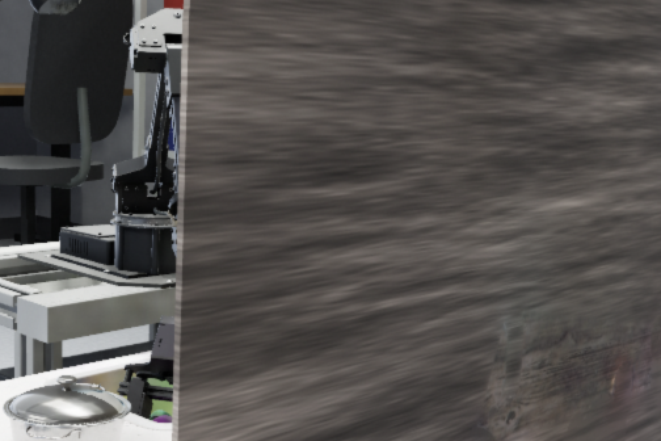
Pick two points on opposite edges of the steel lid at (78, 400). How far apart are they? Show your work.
Physical size ≈ 8.3 cm
Opposite edges: (12, 400), (120, 400)
Size in pixels = 120 − 12 = 108 px
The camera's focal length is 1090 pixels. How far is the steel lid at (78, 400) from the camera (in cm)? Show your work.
Depth = focal length × physical size / size in pixels = 1090 × 8.3 / 108 = 83.8 cm
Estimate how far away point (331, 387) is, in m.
0.731
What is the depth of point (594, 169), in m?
0.925
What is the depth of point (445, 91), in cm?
76.0
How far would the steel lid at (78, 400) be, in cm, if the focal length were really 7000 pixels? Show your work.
Depth = focal length × physical size / size in pixels = 7000 × 8.3 / 108 = 538.0 cm
